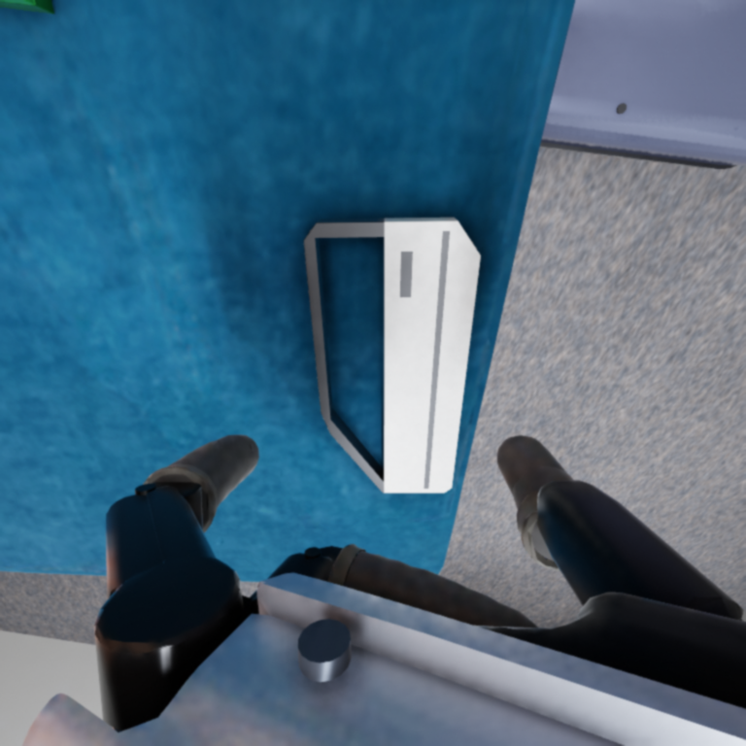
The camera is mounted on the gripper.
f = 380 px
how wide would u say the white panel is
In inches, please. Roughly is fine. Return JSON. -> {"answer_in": 3}
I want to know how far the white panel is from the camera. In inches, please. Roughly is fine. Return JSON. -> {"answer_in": 7}
